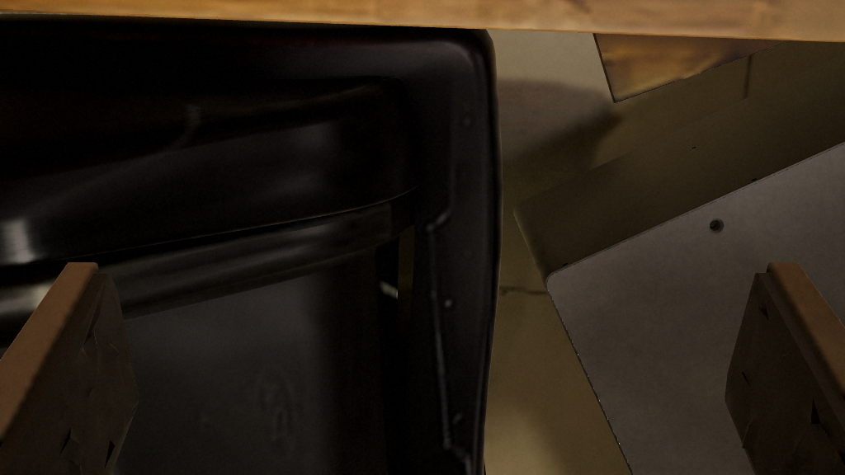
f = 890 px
So is the point at <713, 54> left of the fingers, or right of them? right
By how much, and which way, is the point at <477, 429> off to the side of the gripper? right: 2.6 cm
How far is the point at <341, 136> laterally from where the fingertips are? left: 3.3 cm
Let me know the depth of the point at <477, 429>. roughly 44.2 cm
What's the remaining forward stroke to the point at <713, 54>? roughly 21.5 cm
